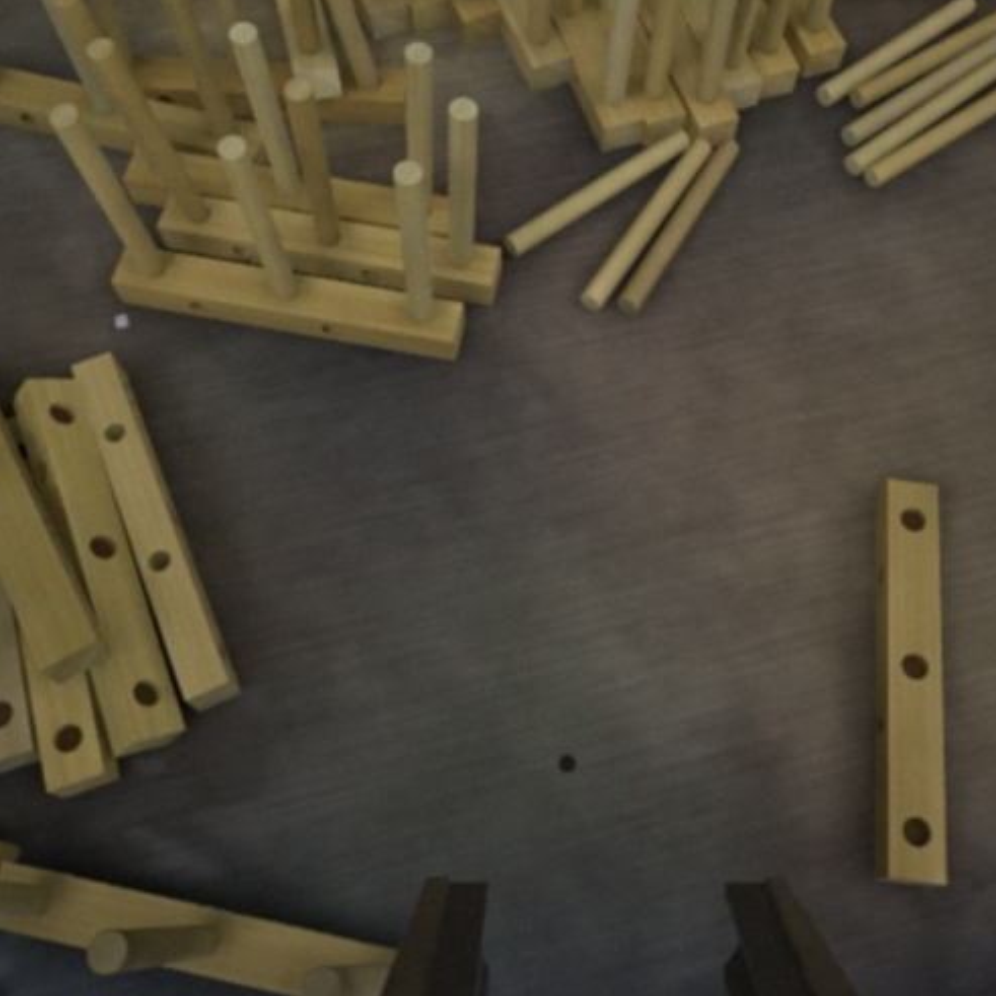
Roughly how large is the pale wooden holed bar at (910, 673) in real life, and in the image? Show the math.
Real span ~ 13.5 cm
Edge pixels: (910, 483), (910, 884)
Span in the image = 884 - 483 = 401 px
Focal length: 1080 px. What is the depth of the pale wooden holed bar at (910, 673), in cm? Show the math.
Distance from the camera = focal length * real span / span in the image = 1080 * 13.5 / 401 = 36.4 cm
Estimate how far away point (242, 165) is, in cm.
34.1
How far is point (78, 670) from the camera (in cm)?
34.1
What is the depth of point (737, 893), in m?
0.199
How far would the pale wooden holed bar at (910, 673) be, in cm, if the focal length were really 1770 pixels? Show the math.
Distance from the camera = focal length * real span / span in the image = 1770 * 13.5 / 401 = 59.6 cm
